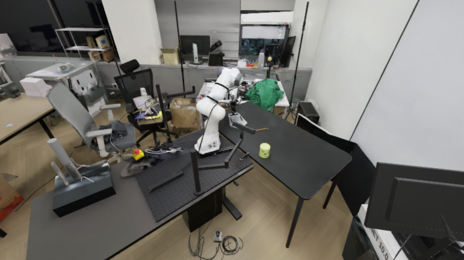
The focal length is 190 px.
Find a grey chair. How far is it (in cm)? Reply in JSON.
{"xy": [82, 123], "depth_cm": 219.0}
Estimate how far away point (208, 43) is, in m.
3.429
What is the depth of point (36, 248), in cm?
103.4
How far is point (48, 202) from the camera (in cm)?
126.1
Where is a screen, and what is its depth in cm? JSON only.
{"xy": [195, 43], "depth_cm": 343.9}
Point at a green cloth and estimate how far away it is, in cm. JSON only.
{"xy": [262, 89], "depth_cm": 240.4}
